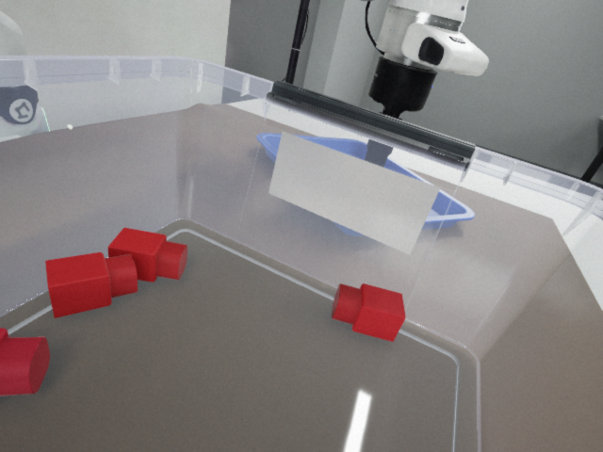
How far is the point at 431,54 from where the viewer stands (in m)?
0.369

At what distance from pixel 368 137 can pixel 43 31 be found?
118.5 cm

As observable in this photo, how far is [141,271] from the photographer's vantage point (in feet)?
0.995

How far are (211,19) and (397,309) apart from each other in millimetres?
1717

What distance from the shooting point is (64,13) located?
1045 millimetres

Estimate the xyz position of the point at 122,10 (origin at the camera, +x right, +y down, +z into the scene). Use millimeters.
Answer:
(-613, -736, 1202)

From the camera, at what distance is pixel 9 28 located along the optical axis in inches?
20.37

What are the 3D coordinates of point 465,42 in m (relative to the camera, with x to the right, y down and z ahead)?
(0.179, -0.200, 0.384)

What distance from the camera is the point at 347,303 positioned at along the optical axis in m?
0.302

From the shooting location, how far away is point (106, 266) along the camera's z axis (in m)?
0.274

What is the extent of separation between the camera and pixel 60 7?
1029 millimetres

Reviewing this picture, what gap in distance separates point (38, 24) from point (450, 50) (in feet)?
3.839

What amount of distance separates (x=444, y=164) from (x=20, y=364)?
12.01 inches

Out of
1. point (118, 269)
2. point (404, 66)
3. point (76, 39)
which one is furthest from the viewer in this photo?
point (76, 39)

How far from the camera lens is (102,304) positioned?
0.900ft

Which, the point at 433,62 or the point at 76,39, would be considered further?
the point at 76,39

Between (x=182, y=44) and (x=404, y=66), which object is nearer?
(x=404, y=66)
